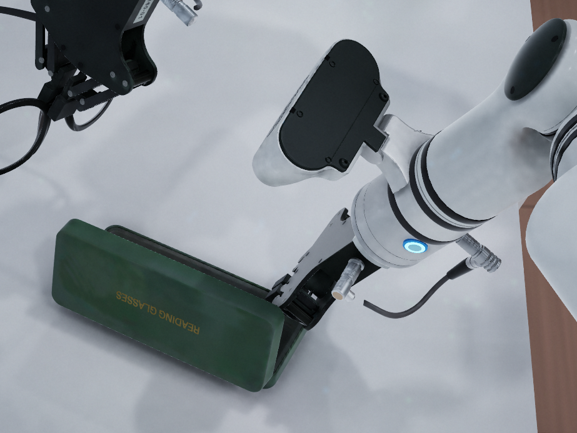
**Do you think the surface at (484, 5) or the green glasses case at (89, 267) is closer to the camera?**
the green glasses case at (89, 267)

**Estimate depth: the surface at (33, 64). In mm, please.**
1186 mm

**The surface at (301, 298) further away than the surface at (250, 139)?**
no

